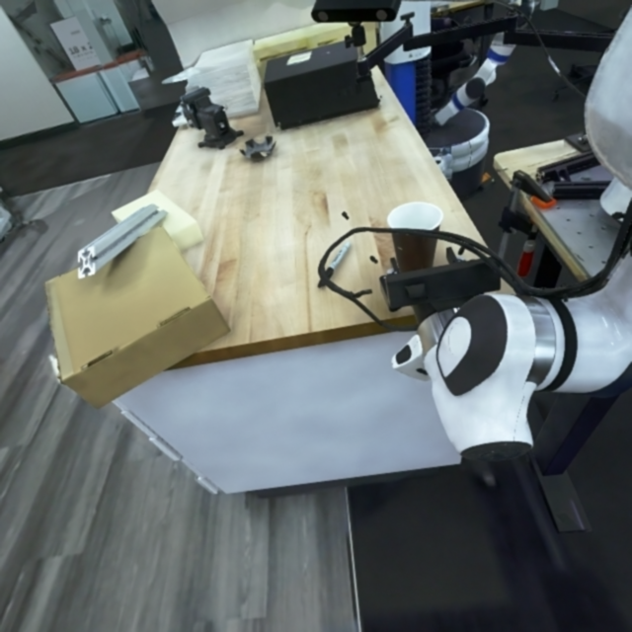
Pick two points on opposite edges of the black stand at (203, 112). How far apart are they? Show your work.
Actual size ≈ 20.6 cm
Opposite edges: (191, 91), (225, 146)
Size in the image = √((225 - 191)² + (146 - 91)²) = 65 px
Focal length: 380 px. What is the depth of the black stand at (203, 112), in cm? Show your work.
Depth = focal length × actual size / size in the image = 380 × 20.6 / 65 = 120.4 cm
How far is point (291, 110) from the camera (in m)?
1.210
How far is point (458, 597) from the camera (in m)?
1.052
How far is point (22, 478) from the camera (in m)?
1.593
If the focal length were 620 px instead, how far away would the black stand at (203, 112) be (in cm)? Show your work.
Depth = focal length × actual size / size in the image = 620 × 20.6 / 65 = 196.5 cm
